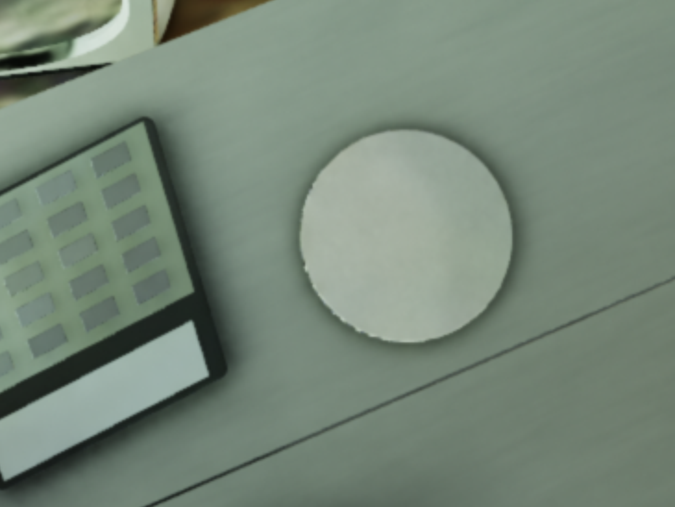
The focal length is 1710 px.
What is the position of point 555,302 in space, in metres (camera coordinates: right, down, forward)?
(0.120, 0.027, 0.940)

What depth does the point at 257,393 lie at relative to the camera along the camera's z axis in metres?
0.920

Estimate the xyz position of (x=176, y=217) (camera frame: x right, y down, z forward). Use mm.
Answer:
(-86, -19, 909)

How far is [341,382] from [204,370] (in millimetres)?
76

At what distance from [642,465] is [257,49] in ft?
1.016

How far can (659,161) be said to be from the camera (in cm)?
95.3

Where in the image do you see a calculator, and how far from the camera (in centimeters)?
(39, 302), 89.7 centimeters

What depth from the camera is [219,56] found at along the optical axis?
0.933 metres

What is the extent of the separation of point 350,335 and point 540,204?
12.8 centimetres

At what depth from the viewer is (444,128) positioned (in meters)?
0.942

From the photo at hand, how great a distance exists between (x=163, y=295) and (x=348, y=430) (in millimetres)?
124

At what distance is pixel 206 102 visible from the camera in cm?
93.0

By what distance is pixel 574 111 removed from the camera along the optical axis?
950mm

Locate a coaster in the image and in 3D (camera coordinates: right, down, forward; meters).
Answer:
(374, 208), at (0.020, -0.025, 0.927)

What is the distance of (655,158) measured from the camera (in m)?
0.953

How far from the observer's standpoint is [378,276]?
0.924m
